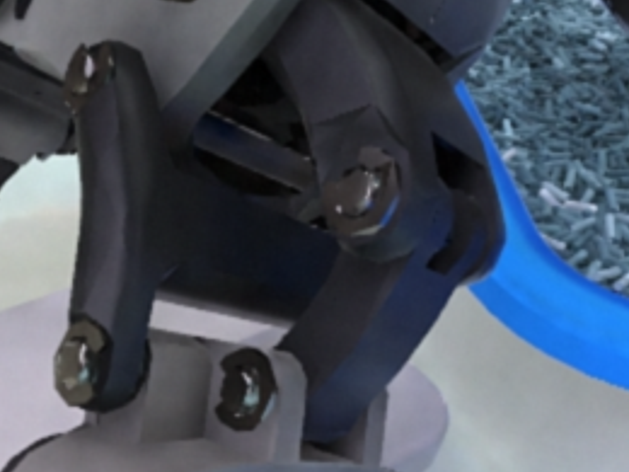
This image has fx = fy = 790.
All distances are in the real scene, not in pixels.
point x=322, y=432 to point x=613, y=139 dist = 8.0in
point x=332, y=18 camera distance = 3.3in
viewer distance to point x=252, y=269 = 3.6in
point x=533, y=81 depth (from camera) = 11.5in
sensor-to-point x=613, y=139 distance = 10.3in
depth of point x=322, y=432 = 3.4in
